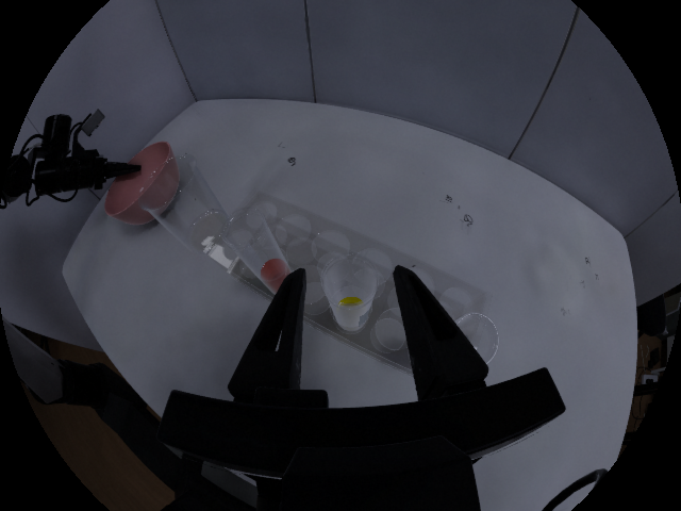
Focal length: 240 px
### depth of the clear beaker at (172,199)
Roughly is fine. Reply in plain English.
The camera is separated from the clear beaker at (172,199) by 0.18 metres.

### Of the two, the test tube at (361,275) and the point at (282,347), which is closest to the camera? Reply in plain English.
Looking at the test tube at (361,275) and the point at (282,347), the camera sits closer to the point at (282,347).

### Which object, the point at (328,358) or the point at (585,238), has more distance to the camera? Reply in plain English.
Looking at the point at (328,358) and the point at (585,238), the one further back is the point at (585,238).

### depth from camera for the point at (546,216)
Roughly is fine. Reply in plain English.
From where the picture was taken, the point at (546,216) is about 0.28 metres away.

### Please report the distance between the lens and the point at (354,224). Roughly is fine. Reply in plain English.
Seen from the camera, the point at (354,224) lies at a depth of 0.28 metres.

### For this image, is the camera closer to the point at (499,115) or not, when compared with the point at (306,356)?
No.

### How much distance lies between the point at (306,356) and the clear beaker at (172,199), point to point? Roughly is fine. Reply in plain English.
A string stretched from the point at (306,356) to the clear beaker at (172,199) would measure 0.20 metres.

